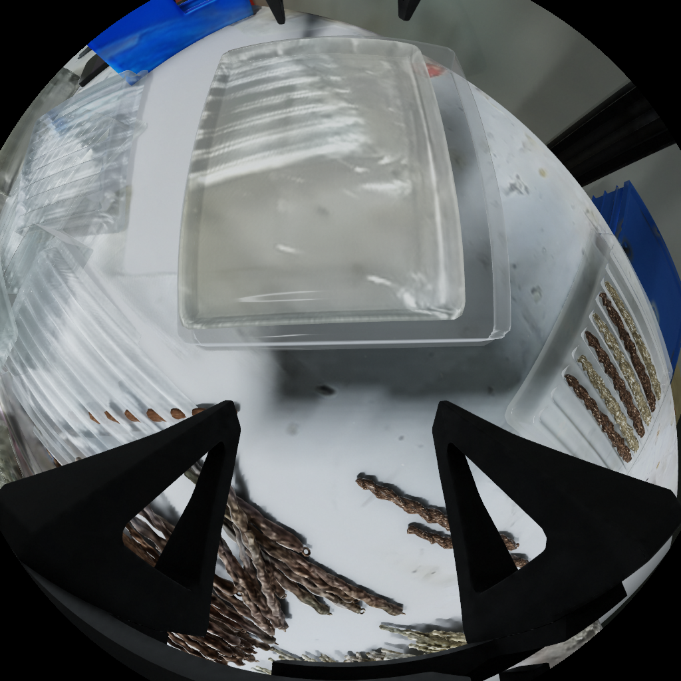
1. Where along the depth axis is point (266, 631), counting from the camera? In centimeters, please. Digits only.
12.3
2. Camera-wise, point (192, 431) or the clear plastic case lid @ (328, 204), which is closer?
point (192, 431)
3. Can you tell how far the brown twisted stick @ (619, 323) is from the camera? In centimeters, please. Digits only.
10.9
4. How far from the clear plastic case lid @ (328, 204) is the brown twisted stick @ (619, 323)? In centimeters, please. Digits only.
19.6
